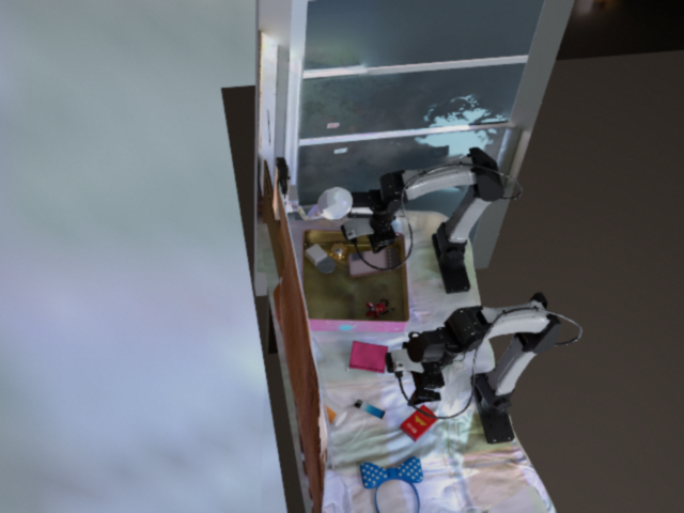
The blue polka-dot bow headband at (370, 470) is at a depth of 269 cm.
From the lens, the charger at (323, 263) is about 303 cm away.
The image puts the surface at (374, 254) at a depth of 307 cm.
